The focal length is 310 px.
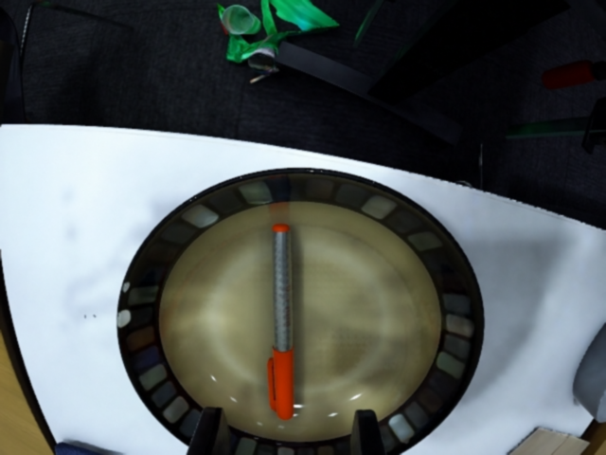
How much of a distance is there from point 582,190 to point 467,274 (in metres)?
1.290

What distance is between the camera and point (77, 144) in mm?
175

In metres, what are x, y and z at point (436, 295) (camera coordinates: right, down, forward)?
(0.074, 0.038, 0.158)

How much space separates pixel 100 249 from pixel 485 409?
0.363m

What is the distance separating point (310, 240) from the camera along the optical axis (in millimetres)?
175

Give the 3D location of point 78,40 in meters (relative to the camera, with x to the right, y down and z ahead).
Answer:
(-0.811, -0.675, 0.759)

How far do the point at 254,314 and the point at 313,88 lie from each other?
2.554 ft

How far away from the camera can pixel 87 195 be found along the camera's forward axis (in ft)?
0.601

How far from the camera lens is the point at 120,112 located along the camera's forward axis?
2.706ft

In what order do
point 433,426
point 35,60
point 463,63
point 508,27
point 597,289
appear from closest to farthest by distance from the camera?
point 433,426 < point 597,289 < point 508,27 < point 463,63 < point 35,60

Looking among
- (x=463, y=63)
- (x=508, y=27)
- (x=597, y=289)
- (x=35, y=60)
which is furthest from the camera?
(x=35, y=60)

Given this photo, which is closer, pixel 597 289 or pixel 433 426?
pixel 433 426

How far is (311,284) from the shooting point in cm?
18.2

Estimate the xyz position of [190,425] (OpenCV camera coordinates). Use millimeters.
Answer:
(-74, 129, 165)

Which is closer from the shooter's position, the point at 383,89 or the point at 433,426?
the point at 433,426

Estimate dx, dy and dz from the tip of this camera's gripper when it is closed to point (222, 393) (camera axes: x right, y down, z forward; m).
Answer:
(-0.050, 0.047, 0.095)

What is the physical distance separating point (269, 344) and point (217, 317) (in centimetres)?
3.8

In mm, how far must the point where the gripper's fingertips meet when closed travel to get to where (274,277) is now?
85

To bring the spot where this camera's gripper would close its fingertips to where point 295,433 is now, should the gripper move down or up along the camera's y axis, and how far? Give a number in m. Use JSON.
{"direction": "down", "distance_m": 0.078}

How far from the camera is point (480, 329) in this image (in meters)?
0.137

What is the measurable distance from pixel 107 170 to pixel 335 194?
0.156 meters

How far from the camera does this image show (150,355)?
0.515 ft

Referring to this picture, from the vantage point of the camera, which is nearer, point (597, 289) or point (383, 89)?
point (597, 289)

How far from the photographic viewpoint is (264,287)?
7.21 inches

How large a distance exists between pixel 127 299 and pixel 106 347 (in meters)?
0.123

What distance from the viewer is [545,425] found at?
24.0 centimetres

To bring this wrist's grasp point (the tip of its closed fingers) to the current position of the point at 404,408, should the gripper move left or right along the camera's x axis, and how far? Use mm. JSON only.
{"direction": "right", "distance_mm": 73}
